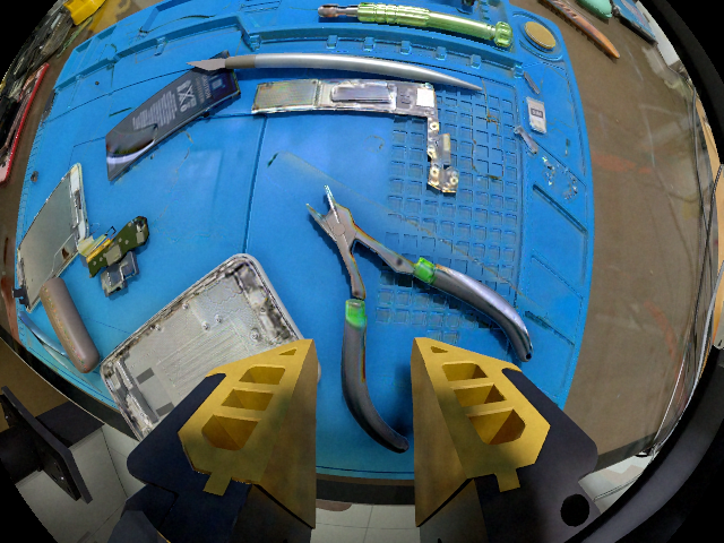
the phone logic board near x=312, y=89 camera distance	4 in
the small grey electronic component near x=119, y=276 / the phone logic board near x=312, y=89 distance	5 in
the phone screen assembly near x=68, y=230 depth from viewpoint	4 in
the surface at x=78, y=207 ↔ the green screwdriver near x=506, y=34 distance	11 in
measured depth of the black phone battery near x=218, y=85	4 in
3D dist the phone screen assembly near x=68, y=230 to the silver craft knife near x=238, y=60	6 in
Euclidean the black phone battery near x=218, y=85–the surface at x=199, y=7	4 in
